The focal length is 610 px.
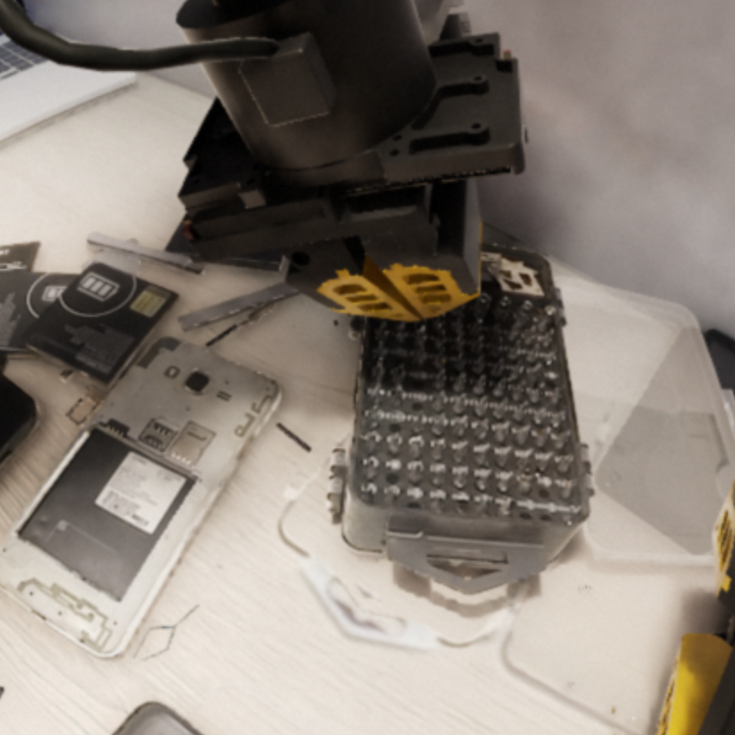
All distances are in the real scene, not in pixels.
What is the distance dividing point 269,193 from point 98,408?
6.22 inches

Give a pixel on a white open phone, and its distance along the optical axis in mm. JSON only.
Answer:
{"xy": [73, 577], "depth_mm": 214}

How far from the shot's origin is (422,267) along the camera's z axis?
18.0 centimetres

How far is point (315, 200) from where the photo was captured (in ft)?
0.51

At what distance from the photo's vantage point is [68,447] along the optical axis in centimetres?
25.1

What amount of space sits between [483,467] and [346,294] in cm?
8.3

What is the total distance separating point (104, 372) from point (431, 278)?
175 millimetres

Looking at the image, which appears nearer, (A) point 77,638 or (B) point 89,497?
(A) point 77,638

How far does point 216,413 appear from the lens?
0.27 meters

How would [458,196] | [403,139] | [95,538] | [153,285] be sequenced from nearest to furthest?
1. [403,139]
2. [458,196]
3. [95,538]
4. [153,285]

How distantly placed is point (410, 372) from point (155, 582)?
0.438 feet

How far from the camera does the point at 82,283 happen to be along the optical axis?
0.32 metres

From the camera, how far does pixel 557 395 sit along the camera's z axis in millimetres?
246

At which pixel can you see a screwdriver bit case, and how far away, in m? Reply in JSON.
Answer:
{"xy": [479, 476], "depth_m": 0.224}

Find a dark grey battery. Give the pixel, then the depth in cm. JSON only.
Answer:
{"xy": [70, 337], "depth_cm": 29.1}

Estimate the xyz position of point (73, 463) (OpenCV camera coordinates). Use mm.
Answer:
(-132, 40, 252)

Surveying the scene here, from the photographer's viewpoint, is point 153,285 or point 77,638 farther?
point 153,285

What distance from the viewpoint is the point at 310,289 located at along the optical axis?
0.20 metres

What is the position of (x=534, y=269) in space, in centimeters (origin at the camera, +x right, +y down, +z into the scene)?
(8.8, -5.3, 31.5)

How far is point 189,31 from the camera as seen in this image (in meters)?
0.12
